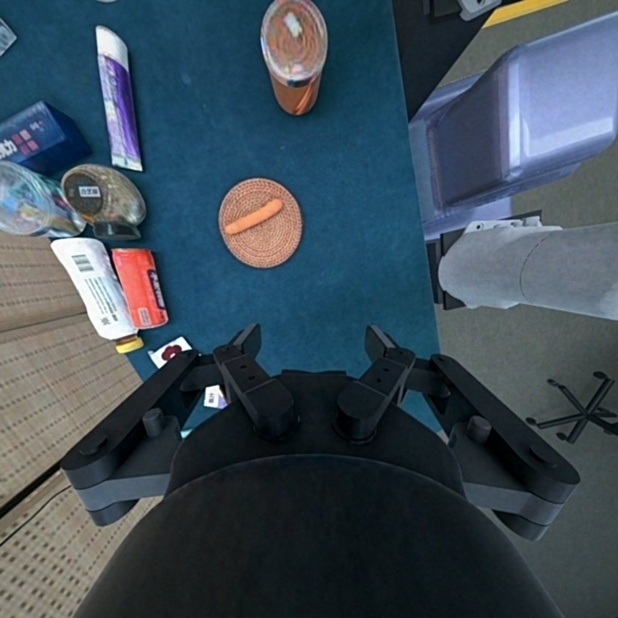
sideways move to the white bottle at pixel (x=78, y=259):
40.5 cm left.
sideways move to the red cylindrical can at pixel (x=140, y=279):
31.8 cm left.
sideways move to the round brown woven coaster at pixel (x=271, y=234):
8.3 cm left.
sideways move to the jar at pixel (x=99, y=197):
33.3 cm left.
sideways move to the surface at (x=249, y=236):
12.6 cm left.
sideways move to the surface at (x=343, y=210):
6.1 cm right.
